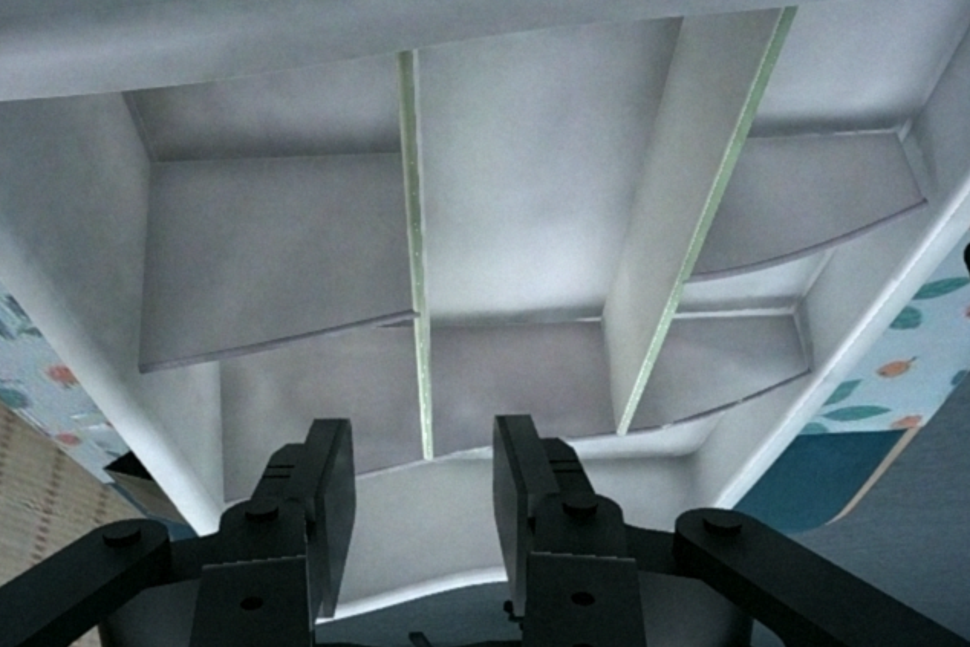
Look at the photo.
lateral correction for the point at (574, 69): right: 1.0 inches
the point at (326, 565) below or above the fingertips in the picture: below
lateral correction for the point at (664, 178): right: 1.7 inches
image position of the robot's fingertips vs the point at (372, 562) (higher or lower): higher
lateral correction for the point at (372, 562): left: 0.7 inches
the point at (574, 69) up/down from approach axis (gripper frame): up: 2.8 inches
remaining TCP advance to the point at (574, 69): 0.6 inches
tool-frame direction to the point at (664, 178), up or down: up
